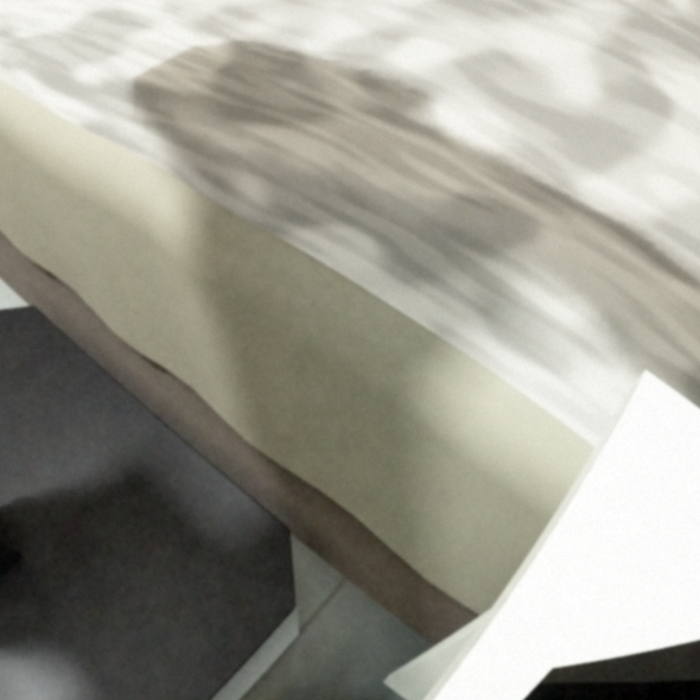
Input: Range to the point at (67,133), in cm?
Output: 42.0 cm
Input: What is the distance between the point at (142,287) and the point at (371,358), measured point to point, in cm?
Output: 23.8 cm
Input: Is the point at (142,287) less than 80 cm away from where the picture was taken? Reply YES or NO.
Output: YES
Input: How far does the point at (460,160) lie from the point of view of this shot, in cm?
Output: 40.5 cm
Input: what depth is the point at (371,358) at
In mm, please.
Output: 332 mm
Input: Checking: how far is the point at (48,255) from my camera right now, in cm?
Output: 62.1 cm
